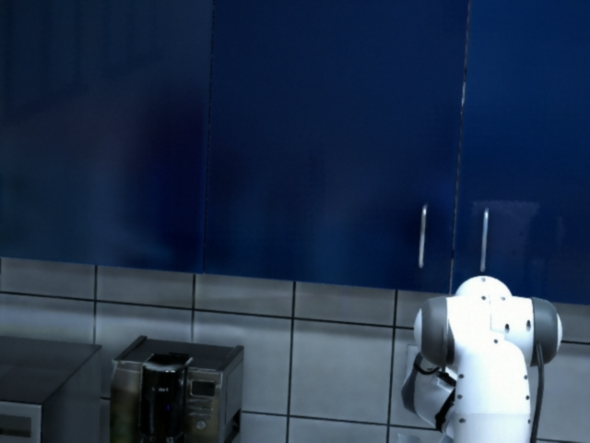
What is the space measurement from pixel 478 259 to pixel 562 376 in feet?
1.644

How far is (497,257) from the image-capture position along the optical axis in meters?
3.014

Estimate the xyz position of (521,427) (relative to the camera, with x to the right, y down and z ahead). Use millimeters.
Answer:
(324, 295, 2511)

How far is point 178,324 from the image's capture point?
351.4 cm

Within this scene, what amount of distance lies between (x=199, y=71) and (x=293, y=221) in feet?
1.009

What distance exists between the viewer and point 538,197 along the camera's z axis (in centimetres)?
298.3

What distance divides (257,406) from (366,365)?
23.9 centimetres

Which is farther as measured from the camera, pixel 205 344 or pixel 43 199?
pixel 205 344

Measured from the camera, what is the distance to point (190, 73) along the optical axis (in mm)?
3034

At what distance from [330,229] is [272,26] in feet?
1.197

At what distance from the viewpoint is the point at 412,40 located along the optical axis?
9.726 feet

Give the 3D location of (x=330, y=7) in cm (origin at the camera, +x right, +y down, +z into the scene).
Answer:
(6.0, -36.2, 297.5)

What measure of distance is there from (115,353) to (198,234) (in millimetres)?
554

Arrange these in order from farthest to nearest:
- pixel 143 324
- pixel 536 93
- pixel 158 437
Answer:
pixel 143 324
pixel 158 437
pixel 536 93

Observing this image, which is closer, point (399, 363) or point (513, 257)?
point (513, 257)

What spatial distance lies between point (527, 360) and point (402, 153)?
533 millimetres

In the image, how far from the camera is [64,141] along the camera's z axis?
309.2 cm

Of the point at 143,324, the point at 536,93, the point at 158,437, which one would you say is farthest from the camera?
the point at 143,324

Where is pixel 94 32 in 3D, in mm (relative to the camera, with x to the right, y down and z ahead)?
(-348, -327, 3046)

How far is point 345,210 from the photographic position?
3.039 metres

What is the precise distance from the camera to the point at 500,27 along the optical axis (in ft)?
9.636

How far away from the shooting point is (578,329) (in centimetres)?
339.0

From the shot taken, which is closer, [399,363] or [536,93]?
[536,93]
